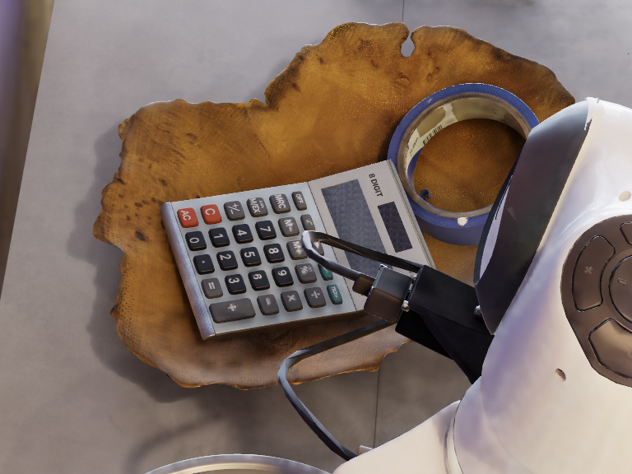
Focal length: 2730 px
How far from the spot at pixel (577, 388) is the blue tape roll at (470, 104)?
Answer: around 58 cm
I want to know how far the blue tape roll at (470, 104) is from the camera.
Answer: around 162 cm
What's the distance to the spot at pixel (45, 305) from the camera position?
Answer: around 158 cm
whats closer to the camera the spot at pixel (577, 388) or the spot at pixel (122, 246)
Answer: the spot at pixel (577, 388)
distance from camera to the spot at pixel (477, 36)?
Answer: around 173 cm
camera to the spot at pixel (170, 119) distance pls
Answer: around 162 cm
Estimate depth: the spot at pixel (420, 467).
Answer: around 116 cm
